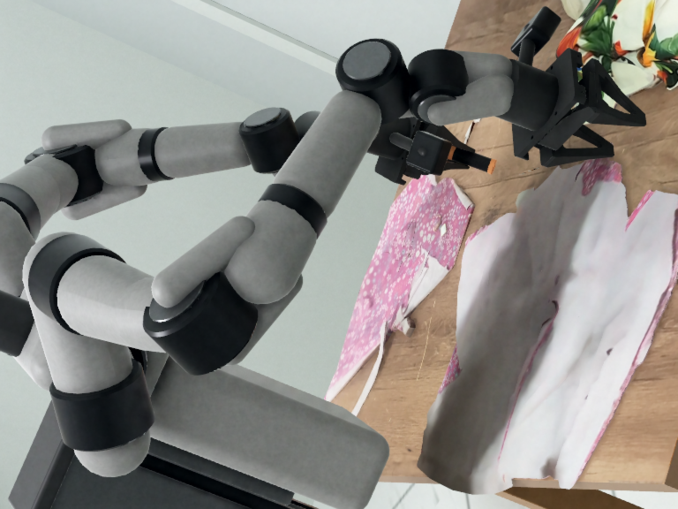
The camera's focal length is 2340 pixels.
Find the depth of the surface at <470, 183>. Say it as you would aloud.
two hundred ninety-two centimetres
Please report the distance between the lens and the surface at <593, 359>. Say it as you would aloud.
two hundred forty-four centimetres
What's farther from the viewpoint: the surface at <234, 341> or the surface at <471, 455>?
the surface at <471, 455>
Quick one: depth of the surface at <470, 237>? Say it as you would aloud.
two hundred eighty-five centimetres
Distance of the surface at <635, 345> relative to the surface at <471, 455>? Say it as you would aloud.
thirty-one centimetres
